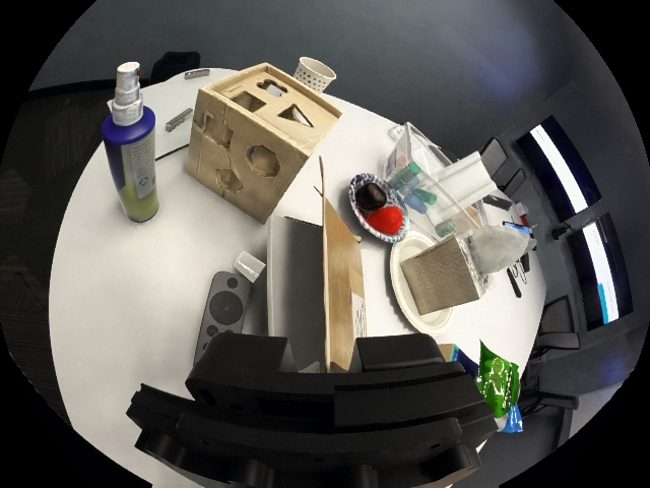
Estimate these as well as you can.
Q: How far into the scene is the whiteboard spray bottle seen at [121, 144], counting from the camera?
A: 4.6 in.
Q: What distance is the cardboard box seen at [343, 264] from the camera at?
A: 9.5 in.
Q: camera to the clear plastic cap seen at [244, 264] distance pls
A: 10.0 in.
Q: How far does the wooden shape sorter cube seen at [281, 141] lie from the point of view of this shot?
A: 7.9 in.
Q: From the camera's point of view, is pixel [264, 250] or the tissue box seen at [447, 276] farther away?
A: The tissue box seen at [447, 276].
Q: Which of pixel [106, 314] or pixel [191, 189] is the shorter distance from the camera?
A: Pixel [106, 314].
